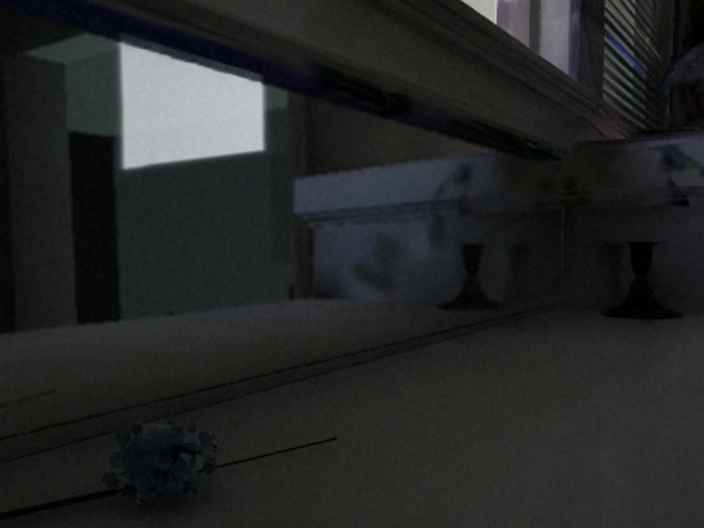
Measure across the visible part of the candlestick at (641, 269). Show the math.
Physical size: about 9.2 cm
Edges: (641, 242), (641, 318)
Apparent size = 318 - 242 = 76 px
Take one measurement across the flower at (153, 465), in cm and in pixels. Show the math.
Physical size: about 2.7 cm
Edges: (149, 425), (158, 503)
Apparent size = sqrt((158 - 149)^2 + (503 - 425)^2) = 79 px
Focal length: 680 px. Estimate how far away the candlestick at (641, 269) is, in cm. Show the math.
Distance from the camera = focal length * physical size / apparent size = 680 * 9.2 / 76 = 82.3 cm
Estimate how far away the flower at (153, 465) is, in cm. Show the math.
Distance from the camera = focal length * physical size / apparent size = 680 * 2.7 / 79 = 23.2 cm
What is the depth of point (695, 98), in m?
1.12
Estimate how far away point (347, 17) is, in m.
0.45
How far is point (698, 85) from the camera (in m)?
1.11
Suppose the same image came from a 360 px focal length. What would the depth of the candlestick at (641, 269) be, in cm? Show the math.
Distance from the camera = focal length * physical size / apparent size = 360 * 9.2 / 76 = 43.6 cm
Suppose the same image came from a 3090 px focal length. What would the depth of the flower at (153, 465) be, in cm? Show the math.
Distance from the camera = focal length * physical size / apparent size = 3090 * 2.7 / 79 = 105.6 cm
